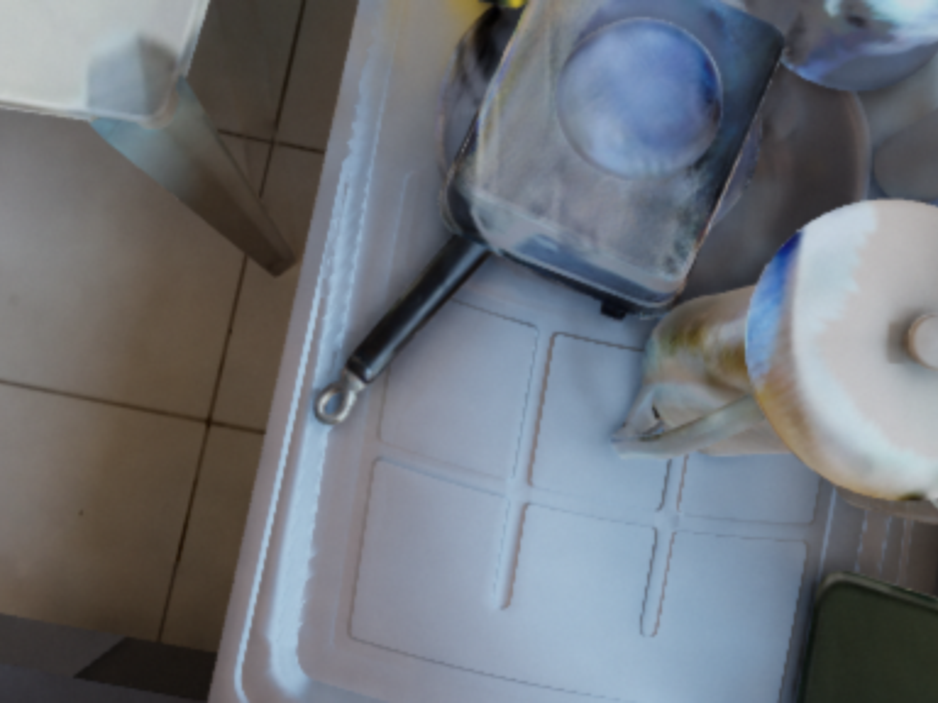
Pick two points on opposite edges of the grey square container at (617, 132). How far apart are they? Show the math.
Actual size ≈ 17.8 cm
Edge pixels: (493, 77), (730, 182)
Apparent size = √((730 − 493)² + (182 − 77)²) = 259 px
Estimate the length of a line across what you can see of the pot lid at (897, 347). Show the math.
Actual size ≈ 15.6 cm
Edge pixels: (897, 200), (897, 500)
Apparent size = 500 − 200 = 300 px
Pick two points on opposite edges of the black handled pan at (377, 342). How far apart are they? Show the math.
Actual size ≈ 18.4 cm
Edge pixels: (315, 419), (474, 241)
Apparent size = √((474 − 315)² + (419 − 241)²) = 239 px
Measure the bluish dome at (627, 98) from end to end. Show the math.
Actual size ≈ 10.9 cm
Edge pixels: (555, 98), (722, 98)
Apparent size = 722 − 555 = 167 px
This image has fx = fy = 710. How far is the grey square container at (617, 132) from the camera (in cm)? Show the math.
Distance from the camera = focal length × actual size / apparent size = 710 × 17.8 / 259 = 48.8 cm
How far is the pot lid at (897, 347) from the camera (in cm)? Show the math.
Distance from the camera = focal length × actual size / apparent size = 710 × 15.6 / 300 = 36.9 cm
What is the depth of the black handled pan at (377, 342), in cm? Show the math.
Distance from the camera = focal length × actual size / apparent size = 710 × 18.4 / 239 = 54.7 cm
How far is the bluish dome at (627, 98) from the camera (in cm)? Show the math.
Distance from the camera = focal length × actual size / apparent size = 710 × 10.9 / 167 = 46.3 cm
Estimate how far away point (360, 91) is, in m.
0.583
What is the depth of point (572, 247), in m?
0.498
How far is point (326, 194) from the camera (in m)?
0.574
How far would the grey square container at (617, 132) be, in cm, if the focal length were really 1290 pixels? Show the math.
Distance from the camera = focal length × actual size / apparent size = 1290 × 17.8 / 259 = 88.7 cm
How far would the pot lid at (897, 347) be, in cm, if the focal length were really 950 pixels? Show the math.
Distance from the camera = focal length × actual size / apparent size = 950 × 15.6 / 300 = 49.4 cm
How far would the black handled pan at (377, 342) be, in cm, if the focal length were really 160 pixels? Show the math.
Distance from the camera = focal length × actual size / apparent size = 160 × 18.4 / 239 = 12.3 cm
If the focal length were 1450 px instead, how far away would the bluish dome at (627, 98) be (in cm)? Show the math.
Distance from the camera = focal length × actual size / apparent size = 1450 × 10.9 / 167 = 94.6 cm
